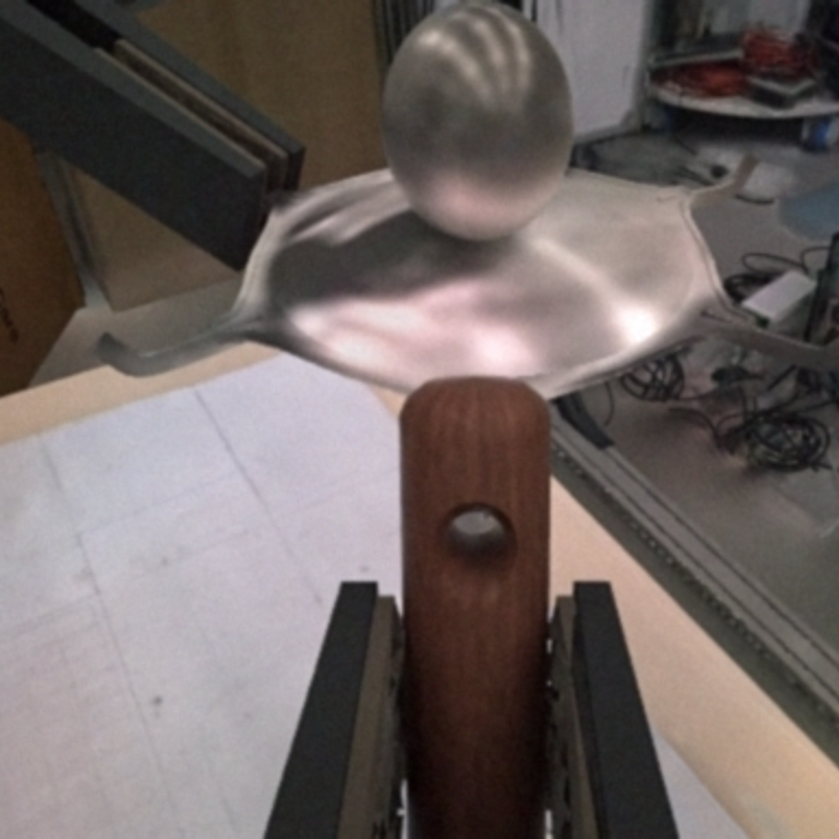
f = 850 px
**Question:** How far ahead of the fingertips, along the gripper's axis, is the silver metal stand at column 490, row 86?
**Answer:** 0.061 m.

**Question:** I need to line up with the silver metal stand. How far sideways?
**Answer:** Right by 0.002 m.

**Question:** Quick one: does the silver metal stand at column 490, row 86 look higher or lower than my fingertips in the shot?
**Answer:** Higher.

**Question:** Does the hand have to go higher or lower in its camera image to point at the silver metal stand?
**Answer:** Up.

